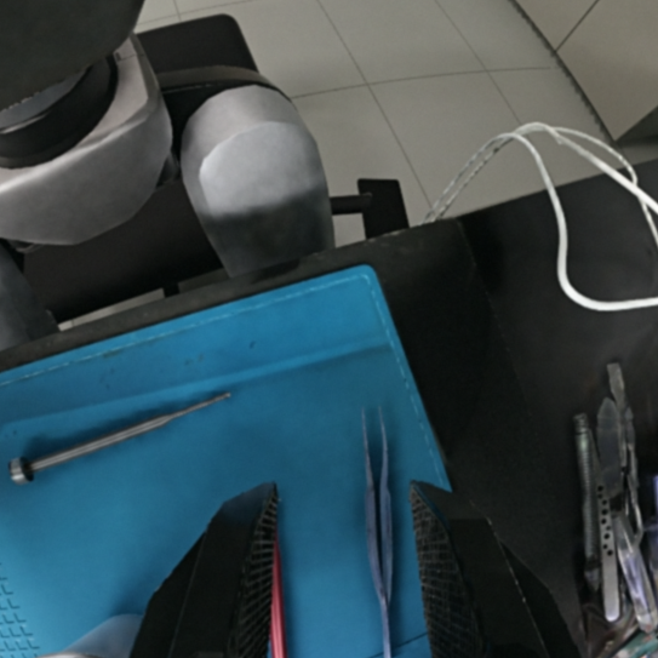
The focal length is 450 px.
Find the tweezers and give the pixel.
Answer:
(370,516)

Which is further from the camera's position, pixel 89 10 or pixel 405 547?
pixel 405 547

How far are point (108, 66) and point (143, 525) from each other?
230 mm

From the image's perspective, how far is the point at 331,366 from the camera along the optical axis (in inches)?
8.05

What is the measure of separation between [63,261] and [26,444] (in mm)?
353

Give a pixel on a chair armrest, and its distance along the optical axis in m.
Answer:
[382, 216], 0.521 m

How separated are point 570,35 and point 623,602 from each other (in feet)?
5.36

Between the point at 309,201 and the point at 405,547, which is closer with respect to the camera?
the point at 405,547

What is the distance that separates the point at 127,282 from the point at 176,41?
14.71 inches

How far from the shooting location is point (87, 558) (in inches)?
6.58

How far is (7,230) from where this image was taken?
0.20 meters

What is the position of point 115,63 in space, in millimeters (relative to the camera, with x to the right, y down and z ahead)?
(-116, -141, 191)

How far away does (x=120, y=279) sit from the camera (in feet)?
1.53

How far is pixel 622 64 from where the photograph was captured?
1.02 metres

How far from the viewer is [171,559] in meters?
0.17

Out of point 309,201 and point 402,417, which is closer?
point 402,417

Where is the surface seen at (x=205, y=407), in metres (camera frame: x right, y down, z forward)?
(-0.055, 0.035, 0.191)

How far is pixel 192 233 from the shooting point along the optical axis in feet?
1.59

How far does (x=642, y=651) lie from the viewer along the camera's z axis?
207 mm
